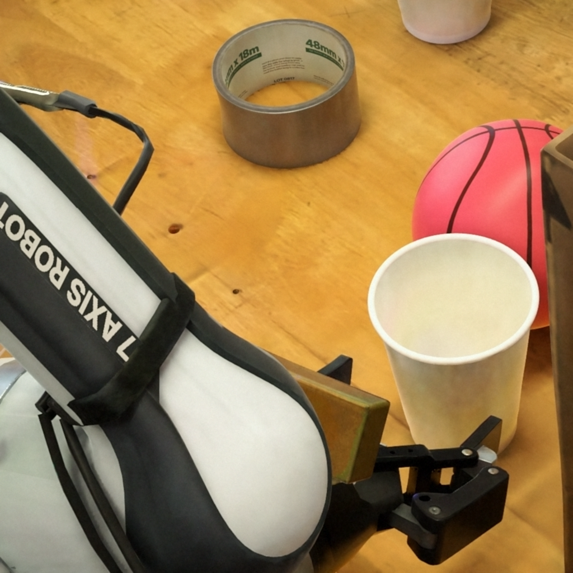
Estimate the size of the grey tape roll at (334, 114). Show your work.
Real size ≈ 8.7 cm
Opposite edges: (219, 102), (357, 84)
Size in the image = sqrt((357 - 219)^2 + (102 - 84)^2) = 139 px
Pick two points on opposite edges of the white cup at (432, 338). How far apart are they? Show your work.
Real size ≈ 8.1 cm
Opposite edges: (374, 328), (525, 355)
Size in the image = sqrt((525 - 374)^2 + (355 - 328)^2) = 153 px
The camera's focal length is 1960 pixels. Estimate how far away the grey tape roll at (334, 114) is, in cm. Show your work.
Depth = focal length * real size / size in the image = 1960 * 8.7 / 139 = 122.7 cm
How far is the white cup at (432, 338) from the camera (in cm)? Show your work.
Depth = focal length * real size / size in the image = 1960 * 8.1 / 153 = 103.8 cm
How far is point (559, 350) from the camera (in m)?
0.869
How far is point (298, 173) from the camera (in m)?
1.236
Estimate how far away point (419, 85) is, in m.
1.277
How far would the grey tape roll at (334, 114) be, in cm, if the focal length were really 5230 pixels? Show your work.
Depth = focal length * real size / size in the image = 5230 * 8.7 / 139 = 327.3 cm
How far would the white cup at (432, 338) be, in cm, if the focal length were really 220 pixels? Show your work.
Depth = focal length * real size / size in the image = 220 * 8.1 / 153 = 11.6 cm
